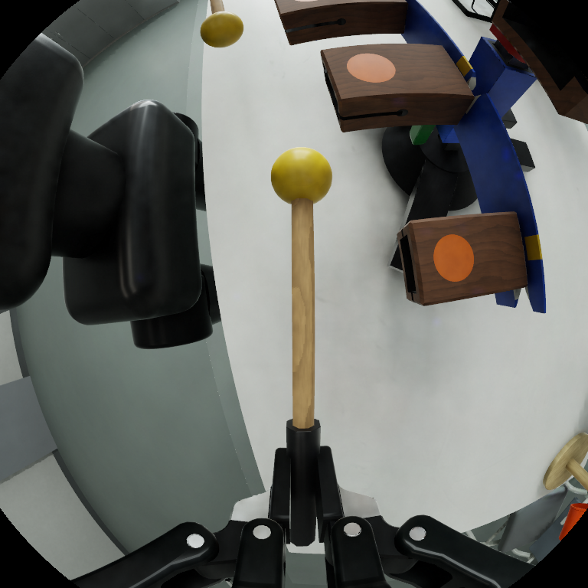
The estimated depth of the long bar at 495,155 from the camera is 8 centimeters.
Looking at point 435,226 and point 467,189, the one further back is point 467,189.
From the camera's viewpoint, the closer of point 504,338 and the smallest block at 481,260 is the smallest block at 481,260.
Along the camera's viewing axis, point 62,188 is 12 centimeters out.
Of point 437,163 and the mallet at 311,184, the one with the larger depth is point 437,163.
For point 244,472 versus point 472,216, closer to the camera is point 472,216.
